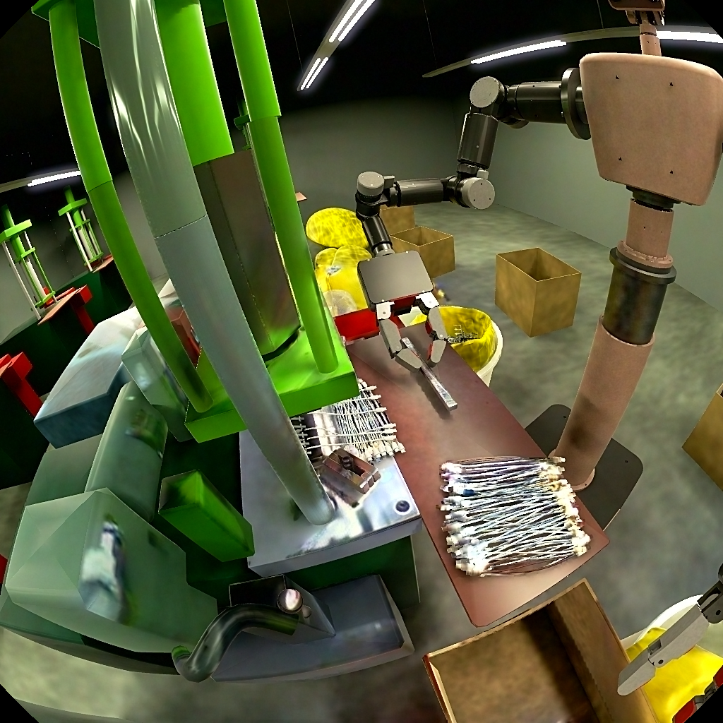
[INFO] greater camera distance (the slotted metal clamp at (345,456), the spot at pixel (377,330)): the spot at pixel (377,330)
[INFO] foreground pick, the spot at pixel (594,436) vs the green machine at (232,526): the green machine at (232,526)
[INFO] the grey metal bar at (435,383) range from camera: 619 millimeters
[INFO] estimated 3D distance, the slotted metal clamp at (345,456) to the green machine at (232,526): 205 millimeters
[INFO] distance from camera to the spot at pixel (109,582): 274 millimeters
